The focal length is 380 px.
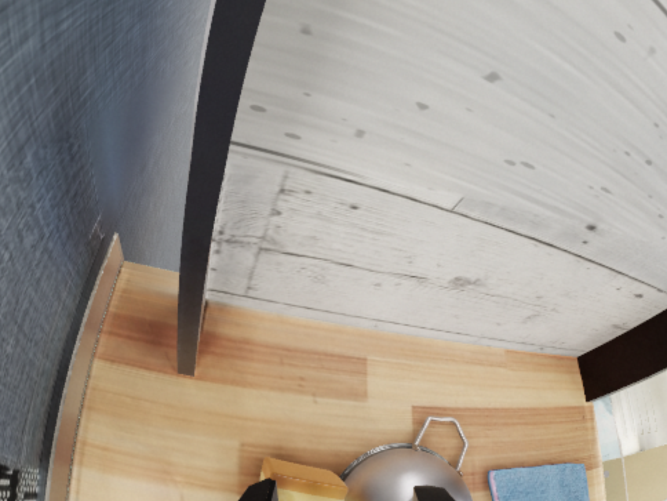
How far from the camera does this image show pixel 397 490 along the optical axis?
163mm

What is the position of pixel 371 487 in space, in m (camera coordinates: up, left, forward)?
(-0.119, -0.018, 0.166)

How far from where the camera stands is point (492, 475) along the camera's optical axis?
20.2 cm

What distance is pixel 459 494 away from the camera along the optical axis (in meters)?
0.169

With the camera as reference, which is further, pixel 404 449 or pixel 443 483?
pixel 404 449

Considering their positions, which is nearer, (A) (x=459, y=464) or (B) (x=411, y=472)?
(B) (x=411, y=472)

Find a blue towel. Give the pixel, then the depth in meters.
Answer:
[545, 494], 0.202 meters

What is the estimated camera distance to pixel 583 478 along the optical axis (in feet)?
0.712

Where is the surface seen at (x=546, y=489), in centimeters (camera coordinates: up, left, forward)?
(-16.8, -15.0, 20.4)

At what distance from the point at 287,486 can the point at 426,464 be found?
79 mm

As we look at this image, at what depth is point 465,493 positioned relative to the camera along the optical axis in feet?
0.565

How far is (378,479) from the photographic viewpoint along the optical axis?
0.170 m

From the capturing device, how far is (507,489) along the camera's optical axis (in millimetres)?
198

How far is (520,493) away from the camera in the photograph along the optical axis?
0.198 meters

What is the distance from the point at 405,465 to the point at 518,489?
0.100 metres

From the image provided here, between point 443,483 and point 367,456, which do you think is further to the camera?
point 367,456

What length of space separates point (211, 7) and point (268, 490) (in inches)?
74.68

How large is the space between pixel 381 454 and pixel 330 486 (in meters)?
0.050
